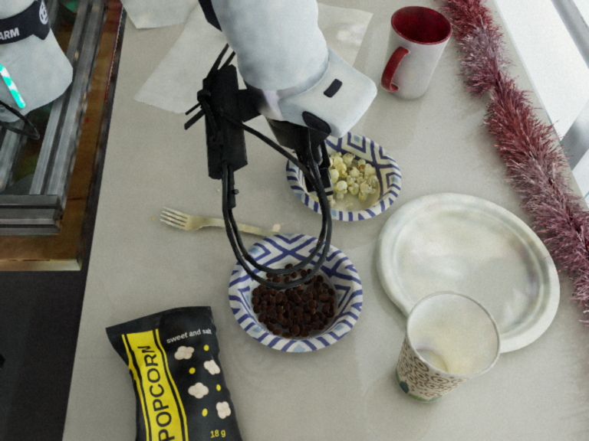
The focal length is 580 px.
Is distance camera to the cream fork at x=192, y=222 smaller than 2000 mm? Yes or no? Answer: yes
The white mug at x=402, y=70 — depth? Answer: about 847 mm
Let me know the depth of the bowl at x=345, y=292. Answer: about 658 mm
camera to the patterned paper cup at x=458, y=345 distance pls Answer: about 606 mm
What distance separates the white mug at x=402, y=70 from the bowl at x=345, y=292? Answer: about 371 mm
